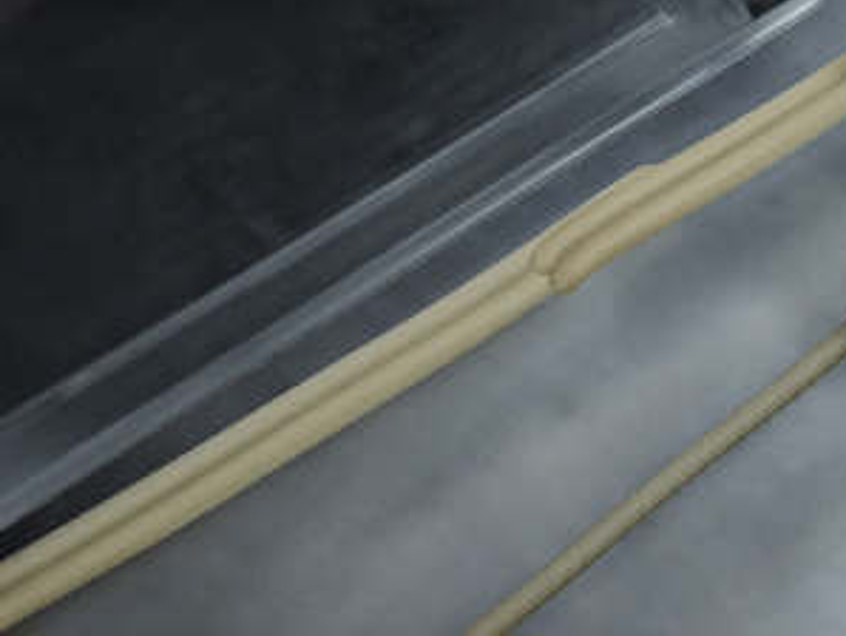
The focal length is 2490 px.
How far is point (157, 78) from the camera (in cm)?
100.1
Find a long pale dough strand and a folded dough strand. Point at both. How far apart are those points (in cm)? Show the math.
Long pale dough strand: at (807, 364), depth ≈ 95.0 cm
Folded dough strand: at (793, 120), depth ≈ 88.9 cm
Offset in the image plane ≈ 9.2 cm
Depth offset = 95.0 − 88.9 = 6.1 cm
Total distance = √(offset in the image plane² + depth offset²) = √(9.2² + 6.1²) = 11.0 cm
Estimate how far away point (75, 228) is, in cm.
95.5
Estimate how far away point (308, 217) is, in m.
0.970
